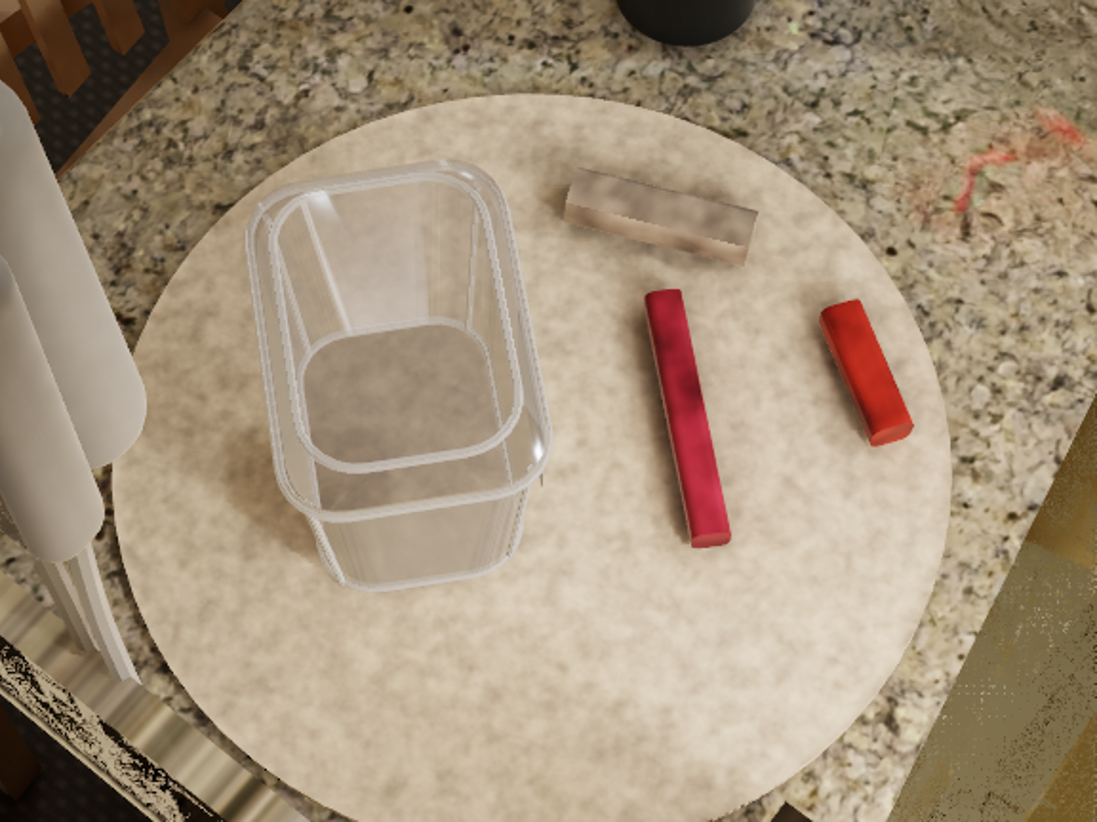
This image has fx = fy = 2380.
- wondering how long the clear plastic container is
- 18.7 centimetres
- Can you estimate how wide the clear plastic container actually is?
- 11.3 centimetres
